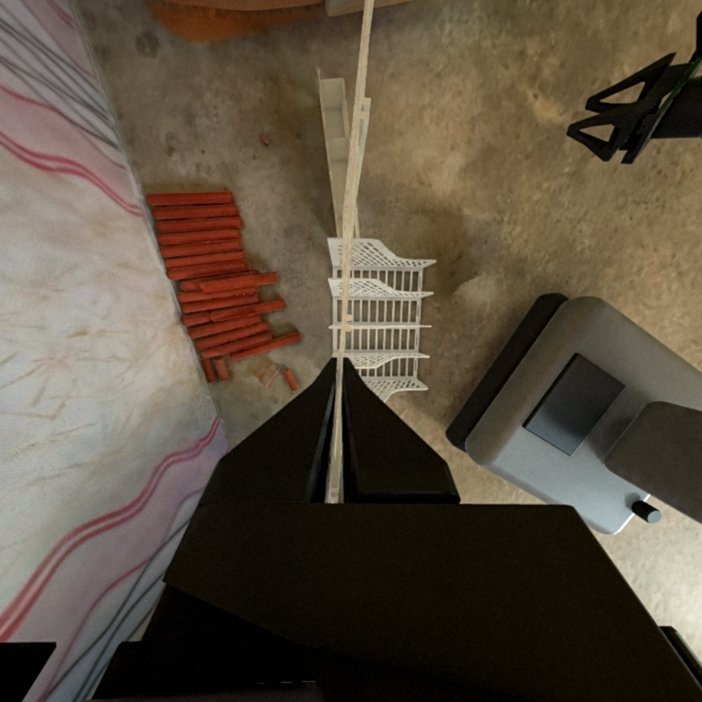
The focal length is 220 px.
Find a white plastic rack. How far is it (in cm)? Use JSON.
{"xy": [388, 267], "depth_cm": 61.6}
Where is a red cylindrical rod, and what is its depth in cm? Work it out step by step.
Pixel: (184, 308)
Endpoints: (180, 308), (258, 296)
Span in the image = √((258 - 180)² + (308 - 296)²) = 79 px
Physical span ≈ 21.0 cm
Depth = focal length · physical span / span in the image = 220 · 21.0 / 79 = 58.5 cm
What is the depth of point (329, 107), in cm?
55.5
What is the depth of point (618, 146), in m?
0.322
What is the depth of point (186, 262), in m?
0.577
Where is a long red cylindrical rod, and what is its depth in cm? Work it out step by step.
Pixel: (285, 339)
Endpoints: (232, 357), (300, 335)
Span in the image = √((300 - 232)² + (357 - 335)²) = 71 px
Physical span ≈ 20.4 cm
Depth = focal length · physical span / span in the image = 220 · 20.4 / 71 = 63.2 cm
